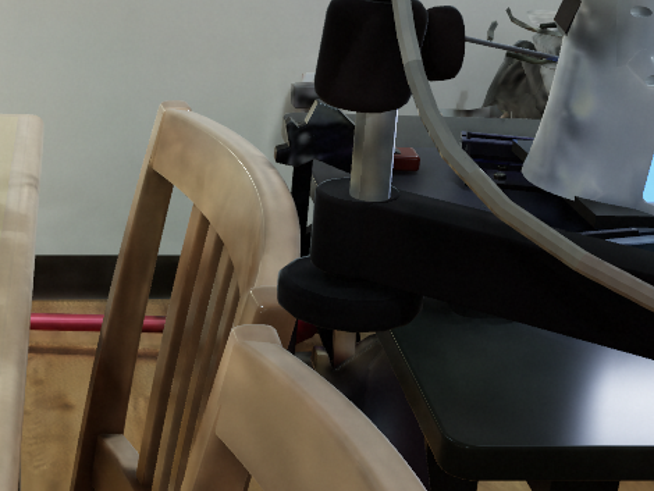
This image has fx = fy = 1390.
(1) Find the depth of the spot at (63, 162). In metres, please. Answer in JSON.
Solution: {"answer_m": 2.89}
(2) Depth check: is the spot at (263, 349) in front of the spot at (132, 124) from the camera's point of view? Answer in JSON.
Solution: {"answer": true}
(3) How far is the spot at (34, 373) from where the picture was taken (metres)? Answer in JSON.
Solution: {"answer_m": 2.63}
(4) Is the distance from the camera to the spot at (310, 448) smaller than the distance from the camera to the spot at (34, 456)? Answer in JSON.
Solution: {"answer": true}
